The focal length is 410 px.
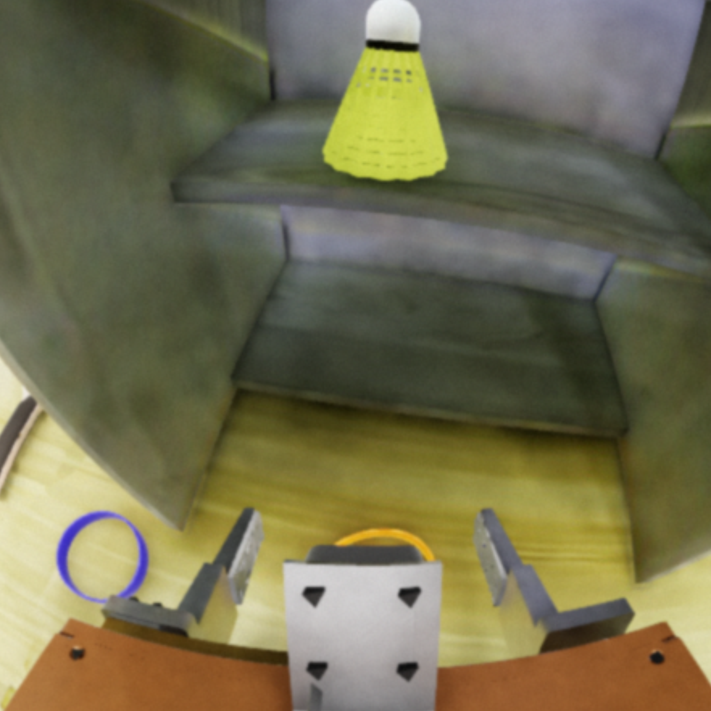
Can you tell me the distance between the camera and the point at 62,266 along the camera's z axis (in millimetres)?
118

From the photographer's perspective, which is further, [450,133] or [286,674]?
[450,133]

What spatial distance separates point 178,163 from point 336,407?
0.195 meters

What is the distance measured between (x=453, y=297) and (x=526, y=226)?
0.188m

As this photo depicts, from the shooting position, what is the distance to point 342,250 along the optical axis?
0.379m

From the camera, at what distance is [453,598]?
210 mm

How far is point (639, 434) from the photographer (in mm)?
244

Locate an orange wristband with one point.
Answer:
(355, 536)

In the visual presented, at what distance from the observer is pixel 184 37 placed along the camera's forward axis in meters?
0.146

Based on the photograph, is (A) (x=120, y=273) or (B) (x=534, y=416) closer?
(A) (x=120, y=273)

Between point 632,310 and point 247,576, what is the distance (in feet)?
1.044

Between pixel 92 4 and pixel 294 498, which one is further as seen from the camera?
pixel 294 498

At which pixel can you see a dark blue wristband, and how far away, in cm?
(94,516), 22.8 cm

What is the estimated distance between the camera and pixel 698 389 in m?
0.183

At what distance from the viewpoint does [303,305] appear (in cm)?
34.0

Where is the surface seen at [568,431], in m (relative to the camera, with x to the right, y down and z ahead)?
(0.155, 0.056, 0.272)

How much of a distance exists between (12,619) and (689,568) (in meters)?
0.482

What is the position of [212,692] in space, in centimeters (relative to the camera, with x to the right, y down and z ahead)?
(-3.1, 7.0, 6.3)

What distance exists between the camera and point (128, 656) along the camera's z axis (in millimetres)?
68
